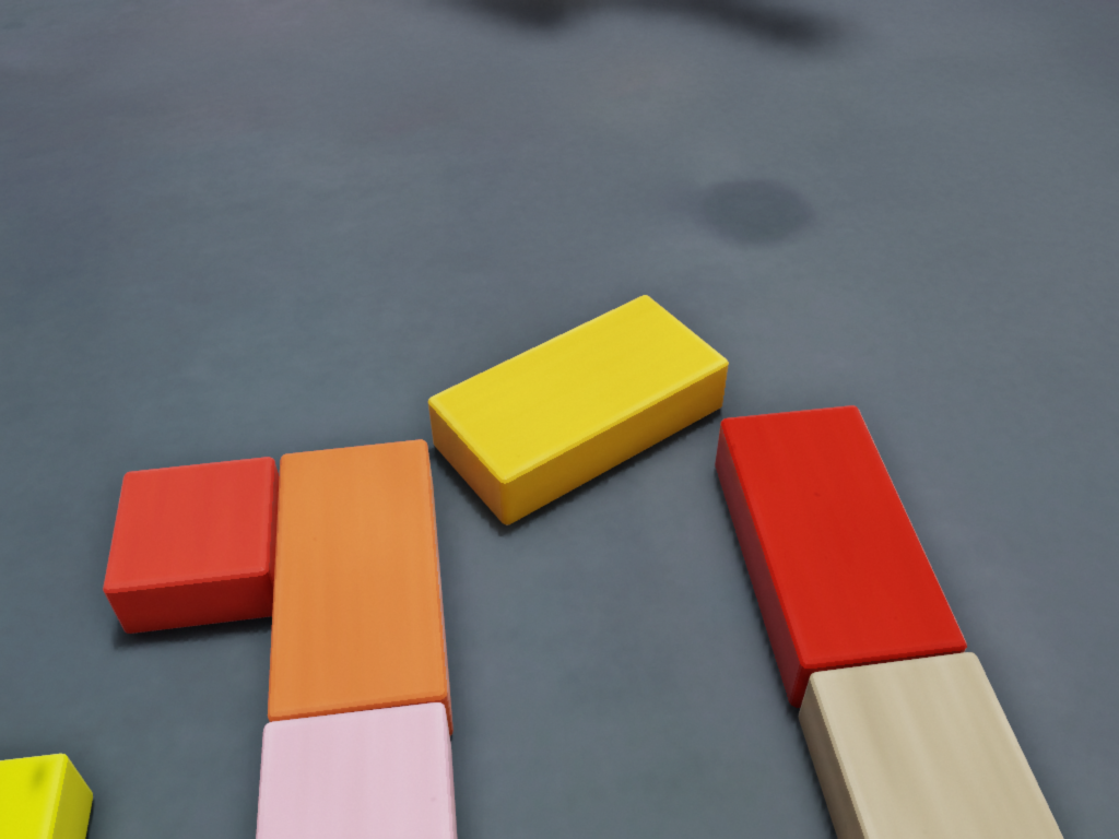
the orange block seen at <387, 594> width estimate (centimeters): 3.0
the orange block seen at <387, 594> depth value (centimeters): 19.8
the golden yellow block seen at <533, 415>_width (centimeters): 3.2
